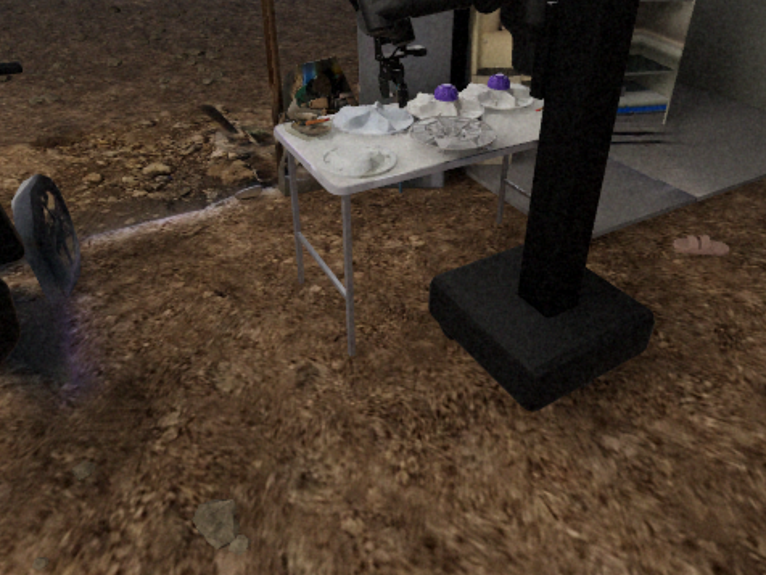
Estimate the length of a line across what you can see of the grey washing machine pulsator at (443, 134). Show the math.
Real size ≈ 30.7 cm
Edges: (409, 134), (496, 134)
Size in the image = 496 − 409 = 87 px
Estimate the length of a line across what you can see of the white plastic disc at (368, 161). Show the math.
Real size ≈ 25.8 cm
Edges: (317, 161), (397, 161)
Size in the image = 397 − 317 = 80 px
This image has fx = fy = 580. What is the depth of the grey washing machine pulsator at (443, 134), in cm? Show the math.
Distance = focal length × real size ÷ size in the image = 580 × 30.7 ÷ 87 = 204.7 cm
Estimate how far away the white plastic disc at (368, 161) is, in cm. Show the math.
Distance = focal length × real size ÷ size in the image = 580 × 25.8 ÷ 80 = 187.1 cm
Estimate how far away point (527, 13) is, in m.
1.600
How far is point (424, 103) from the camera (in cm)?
229.6
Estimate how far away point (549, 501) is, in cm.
164.5
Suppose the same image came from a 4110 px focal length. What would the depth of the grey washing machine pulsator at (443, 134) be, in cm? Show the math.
Distance = focal length × real size ÷ size in the image = 4110 × 30.7 ÷ 87 = 1450.3 cm
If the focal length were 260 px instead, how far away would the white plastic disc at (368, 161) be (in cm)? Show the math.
Distance = focal length × real size ÷ size in the image = 260 × 25.8 ÷ 80 = 83.8 cm
